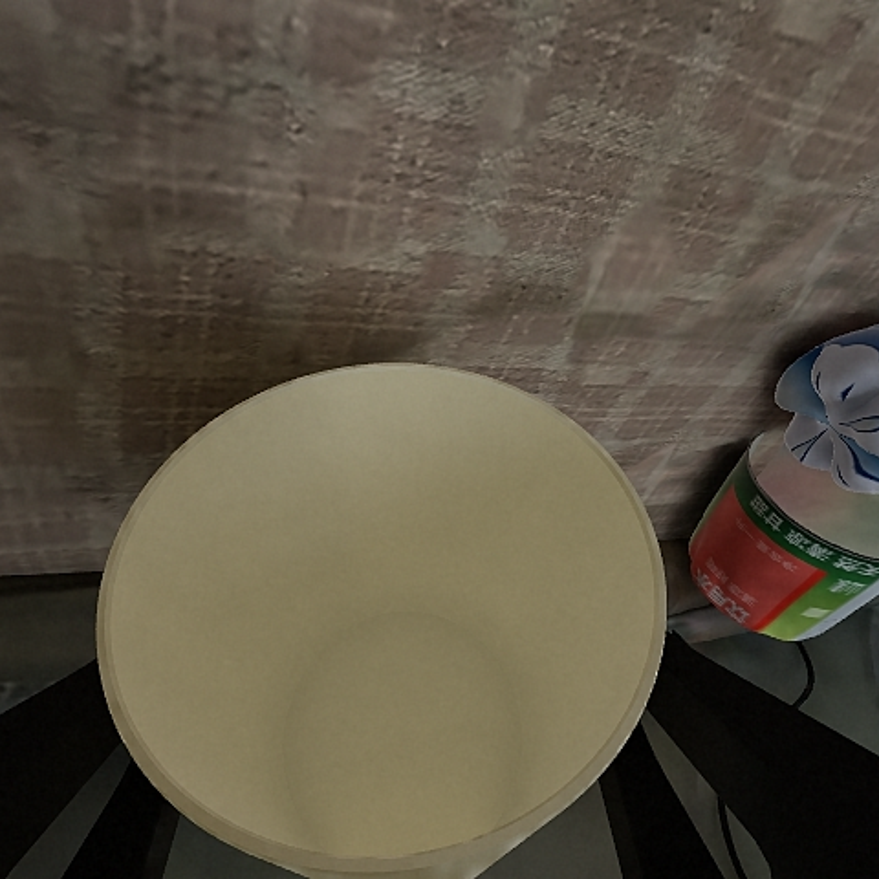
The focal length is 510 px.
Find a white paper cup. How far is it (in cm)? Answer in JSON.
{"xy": [378, 614], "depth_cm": 16.0}
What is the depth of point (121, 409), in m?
0.15
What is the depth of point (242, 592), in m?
0.11
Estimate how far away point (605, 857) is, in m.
0.21
